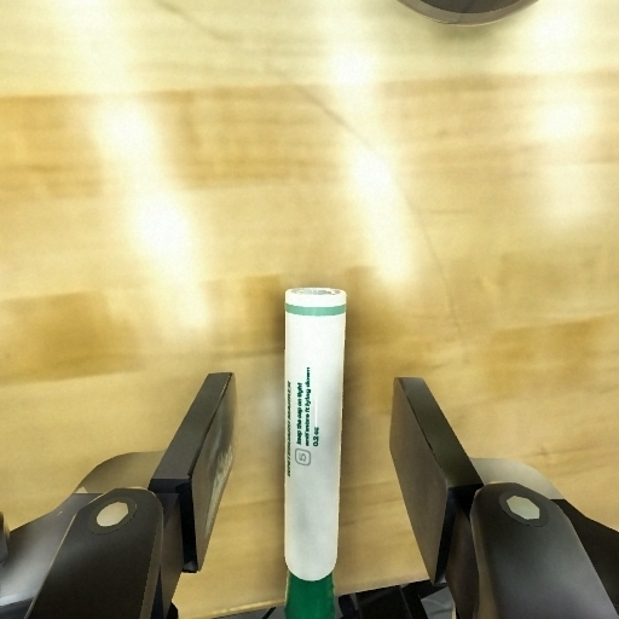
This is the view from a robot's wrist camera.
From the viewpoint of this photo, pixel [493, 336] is five inches away.
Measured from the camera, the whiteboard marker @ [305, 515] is four inches away.
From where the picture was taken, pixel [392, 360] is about five inches away.
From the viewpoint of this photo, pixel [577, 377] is five inches away.
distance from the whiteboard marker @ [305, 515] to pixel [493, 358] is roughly three inches
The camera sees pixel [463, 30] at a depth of four inches.
